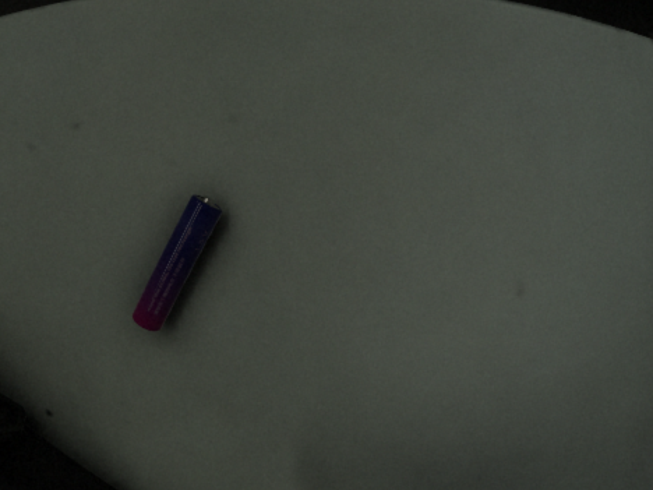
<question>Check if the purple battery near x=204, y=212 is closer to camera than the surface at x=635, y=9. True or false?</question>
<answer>true</answer>
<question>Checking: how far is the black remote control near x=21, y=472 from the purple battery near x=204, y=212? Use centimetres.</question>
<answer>12.5 cm</answer>
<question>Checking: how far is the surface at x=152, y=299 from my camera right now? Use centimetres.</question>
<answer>12.6 cm</answer>
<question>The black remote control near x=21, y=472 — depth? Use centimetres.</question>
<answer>12.9 cm</answer>
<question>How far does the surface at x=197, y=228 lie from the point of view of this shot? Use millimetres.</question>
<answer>123 mm</answer>
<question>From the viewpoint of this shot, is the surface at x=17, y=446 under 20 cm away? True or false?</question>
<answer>true</answer>
